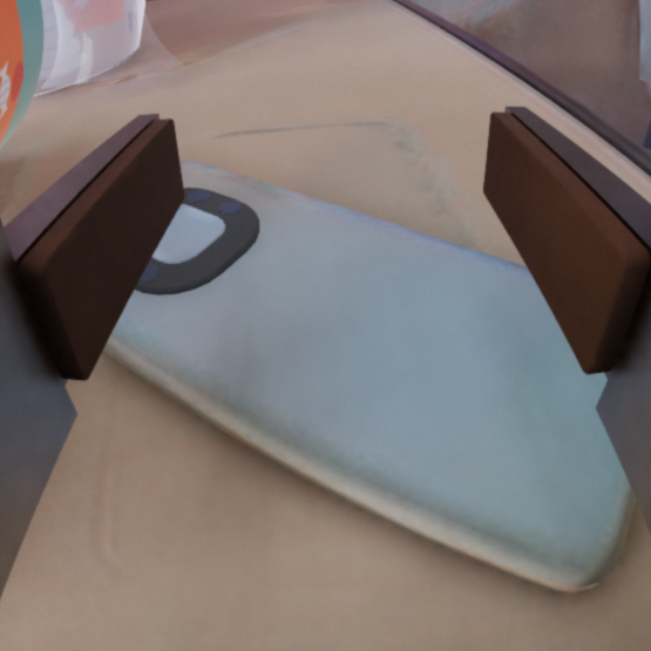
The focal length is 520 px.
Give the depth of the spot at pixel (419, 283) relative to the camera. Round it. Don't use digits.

Twelve centimetres.

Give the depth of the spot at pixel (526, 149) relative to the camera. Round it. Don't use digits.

Six centimetres.

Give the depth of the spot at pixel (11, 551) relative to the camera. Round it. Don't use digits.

Four centimetres.

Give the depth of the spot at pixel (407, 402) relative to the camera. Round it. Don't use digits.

Ten centimetres.

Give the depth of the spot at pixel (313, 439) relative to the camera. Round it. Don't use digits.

Nine centimetres.

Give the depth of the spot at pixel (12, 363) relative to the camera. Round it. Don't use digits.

Four centimetres.

